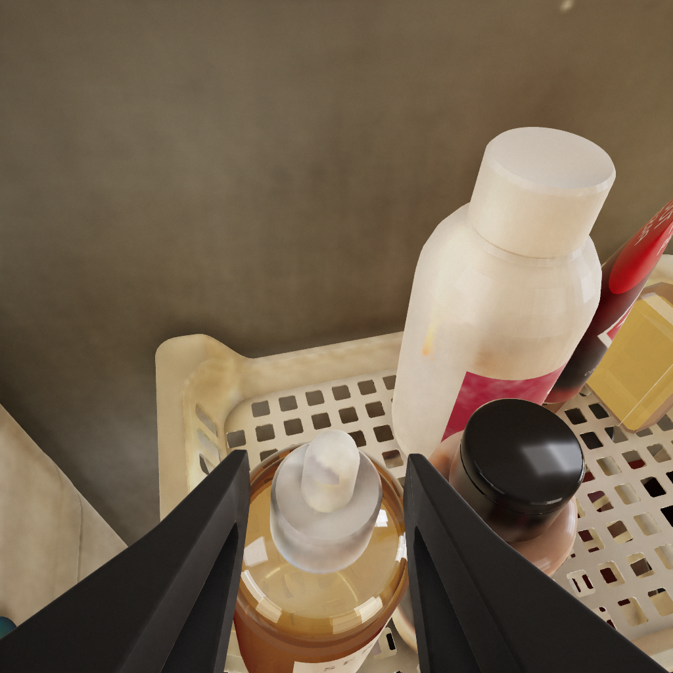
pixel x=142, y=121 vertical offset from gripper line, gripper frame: up: 62 millimetres
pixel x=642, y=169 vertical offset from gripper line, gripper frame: up: 34 millimetres
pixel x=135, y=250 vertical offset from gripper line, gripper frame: up: 12 millimetres
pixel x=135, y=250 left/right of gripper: left
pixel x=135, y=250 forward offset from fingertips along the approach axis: 113 millimetres
